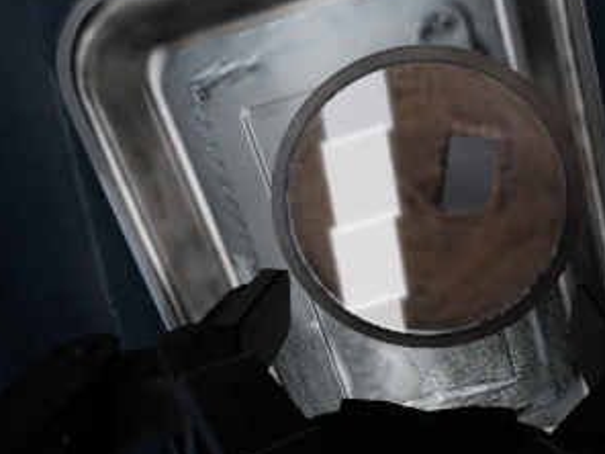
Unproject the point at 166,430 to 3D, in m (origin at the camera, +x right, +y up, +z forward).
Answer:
(-0.025, -0.042, 0.110)

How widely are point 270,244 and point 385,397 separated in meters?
0.089

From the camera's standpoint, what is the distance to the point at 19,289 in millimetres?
254

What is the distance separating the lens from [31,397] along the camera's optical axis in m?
0.095

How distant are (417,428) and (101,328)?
0.202 meters

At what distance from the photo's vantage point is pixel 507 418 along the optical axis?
0.254 ft

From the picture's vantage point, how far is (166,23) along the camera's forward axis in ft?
0.624

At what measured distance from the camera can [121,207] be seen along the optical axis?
0.202 m

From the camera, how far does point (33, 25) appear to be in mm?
213

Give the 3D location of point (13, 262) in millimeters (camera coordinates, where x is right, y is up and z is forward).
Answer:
(-120, -15, 250)

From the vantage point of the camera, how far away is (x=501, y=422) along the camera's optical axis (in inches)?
2.97

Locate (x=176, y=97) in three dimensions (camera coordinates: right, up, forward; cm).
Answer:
(-4.5, 5.2, 20.5)

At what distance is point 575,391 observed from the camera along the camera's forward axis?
0.196m

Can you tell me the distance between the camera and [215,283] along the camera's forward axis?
221 mm
